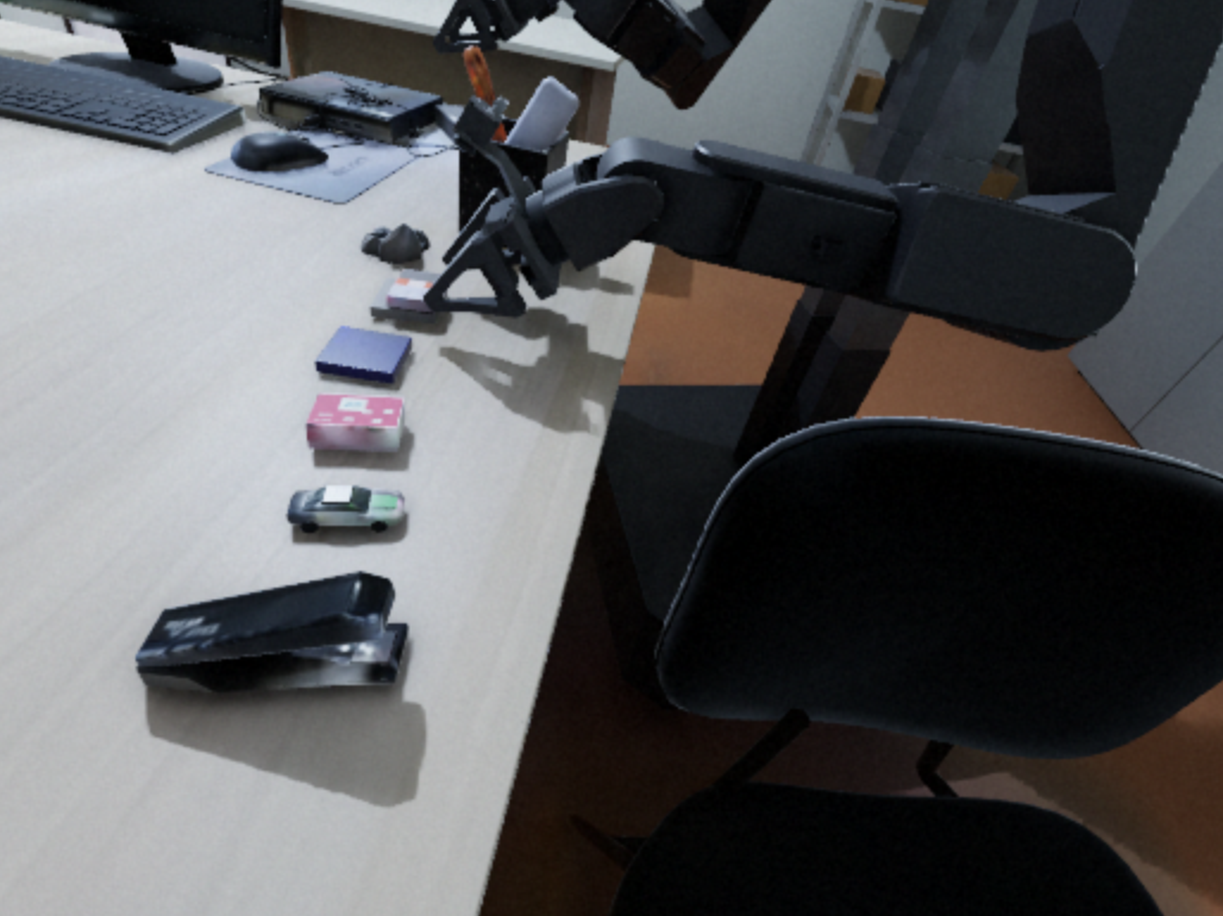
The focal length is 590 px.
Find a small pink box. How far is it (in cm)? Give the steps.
Location: (334, 419)
Edges: (307, 420), (404, 424)
Span in the image = √((404 − 307)² + (424 − 420)²) = 97 px
Real span ≈ 5.8 cm
Depth = focal length × real span ÷ span in the image = 590 × 5.8 ÷ 97 = 35.3 cm
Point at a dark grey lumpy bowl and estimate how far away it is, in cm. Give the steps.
Location: (415, 243)
Edges: (361, 243), (430, 243)
Span in the image = 430 − 361 = 69 px
Real span ≈ 6.6 cm
Depth = focal length × real span ÷ span in the image = 590 × 6.6 ÷ 69 = 56.4 cm
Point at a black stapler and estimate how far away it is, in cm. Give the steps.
Location: (253, 648)
Edges: (269, 587), (274, 689)
Span in the image = √((274 − 269)² + (689 − 587)²) = 102 px
Real span ≈ 4.5 cm
Depth = focal length × real span ÷ span in the image = 590 × 4.5 ÷ 102 = 26.0 cm
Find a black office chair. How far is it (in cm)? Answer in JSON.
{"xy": [1064, 619], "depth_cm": 39.2}
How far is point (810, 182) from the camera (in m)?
0.417
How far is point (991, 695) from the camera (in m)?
0.445
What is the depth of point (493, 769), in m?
0.251
